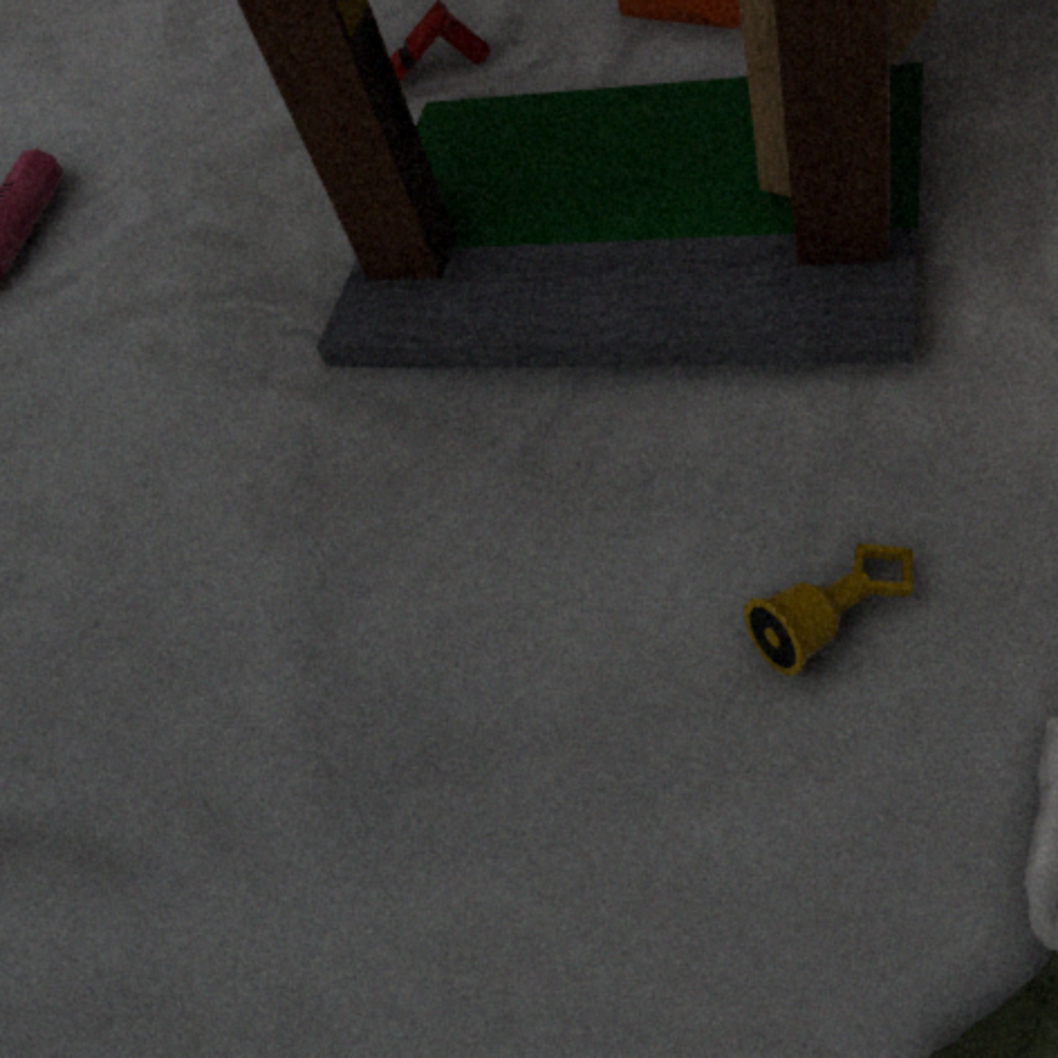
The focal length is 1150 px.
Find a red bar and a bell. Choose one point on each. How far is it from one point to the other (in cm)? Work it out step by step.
Red bar: pixel (451, 25), depth ≈ 62.0 cm
Bell: pixel (801, 613), depth ≈ 36.0 cm
Offset across the image ≈ 32.6 cm
Depth offset = 62.0 - 36.0 = 26.0 cm
Distance = sqrt(offset across the image^2 + depth offset^2) = sqrt(32.6^2 + 26.0^2) = 41.7 cm
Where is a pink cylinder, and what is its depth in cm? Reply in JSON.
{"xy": [5, 240], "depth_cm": 60.3}
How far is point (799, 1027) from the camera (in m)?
0.307
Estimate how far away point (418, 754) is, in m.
0.379
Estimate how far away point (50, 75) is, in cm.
72.1
